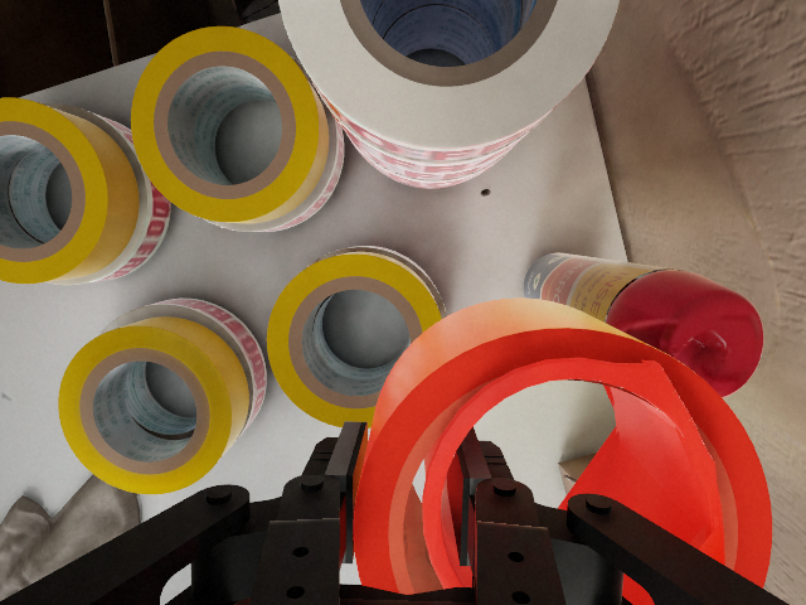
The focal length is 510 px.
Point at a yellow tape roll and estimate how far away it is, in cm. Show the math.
Location: (195, 357)
Edges: (128, 325), (182, 488)
Apparent size = √((182 − 128)² + (488 − 325)²) = 172 px
True size ≈ 12.9 cm
Distance from the camera = focal length × true size / apparent size = 510 × 12.9 / 172 = 38.2 cm
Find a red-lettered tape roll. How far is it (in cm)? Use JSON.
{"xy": [208, 314], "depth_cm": 41.2}
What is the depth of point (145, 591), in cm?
8.2
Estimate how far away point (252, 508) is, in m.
0.109
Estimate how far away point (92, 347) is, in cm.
36.9
